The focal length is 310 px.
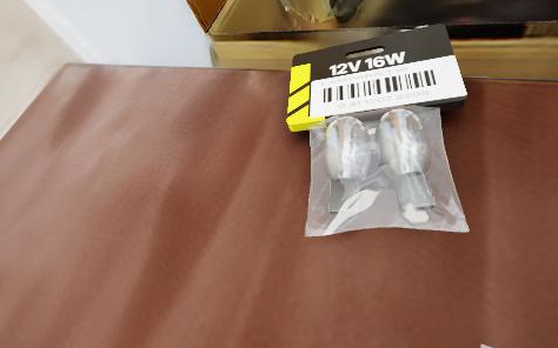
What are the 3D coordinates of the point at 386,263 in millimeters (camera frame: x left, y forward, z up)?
(-31, 87, -26)

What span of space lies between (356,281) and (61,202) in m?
0.137

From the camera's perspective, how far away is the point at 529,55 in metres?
0.213

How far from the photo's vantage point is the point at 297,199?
0.106m

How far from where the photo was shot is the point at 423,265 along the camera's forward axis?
3.30 inches

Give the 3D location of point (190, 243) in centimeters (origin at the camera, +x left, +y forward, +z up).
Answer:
(3.2, 11.1, -2.5)

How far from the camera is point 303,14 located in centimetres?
49.5

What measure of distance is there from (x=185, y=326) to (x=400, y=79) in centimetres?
10.8

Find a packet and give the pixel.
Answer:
[352,121]

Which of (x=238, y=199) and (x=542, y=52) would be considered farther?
(x=542, y=52)

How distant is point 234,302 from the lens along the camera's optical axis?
95 millimetres

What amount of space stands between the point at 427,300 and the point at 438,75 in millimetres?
70

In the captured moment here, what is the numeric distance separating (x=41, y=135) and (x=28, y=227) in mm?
62

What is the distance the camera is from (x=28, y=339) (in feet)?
0.369

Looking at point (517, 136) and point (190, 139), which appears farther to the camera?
point (190, 139)

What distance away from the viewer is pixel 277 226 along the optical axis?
10.3cm

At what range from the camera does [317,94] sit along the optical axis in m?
0.114

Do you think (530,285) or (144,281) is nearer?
(530,285)
